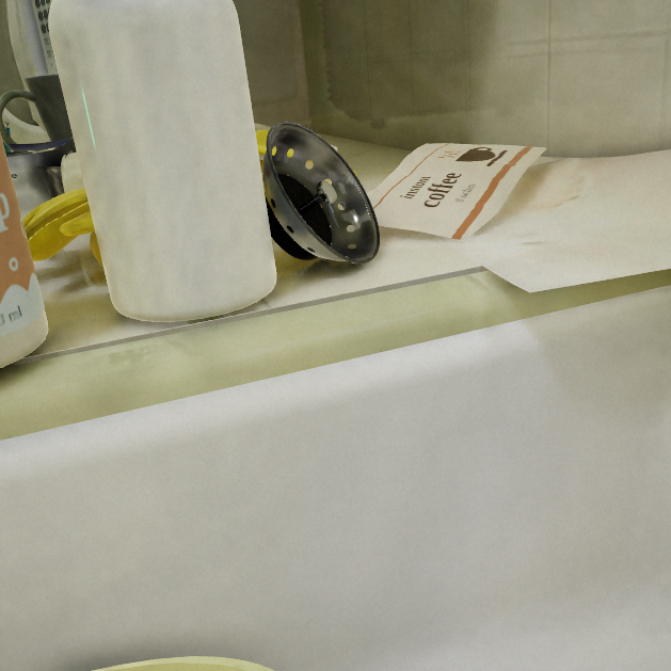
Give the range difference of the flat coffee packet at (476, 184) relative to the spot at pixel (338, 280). 9.7 cm
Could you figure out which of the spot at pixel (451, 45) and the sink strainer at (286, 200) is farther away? The spot at pixel (451, 45)
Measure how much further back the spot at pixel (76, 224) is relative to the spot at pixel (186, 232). 5.8 cm
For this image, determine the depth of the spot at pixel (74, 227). 33.8 cm
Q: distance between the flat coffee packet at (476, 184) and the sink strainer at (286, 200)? 15.7 cm
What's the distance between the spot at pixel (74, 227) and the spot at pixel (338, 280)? 12.7 cm
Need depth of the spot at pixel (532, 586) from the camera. 34.3 cm
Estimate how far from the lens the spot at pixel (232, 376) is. 28.5 cm
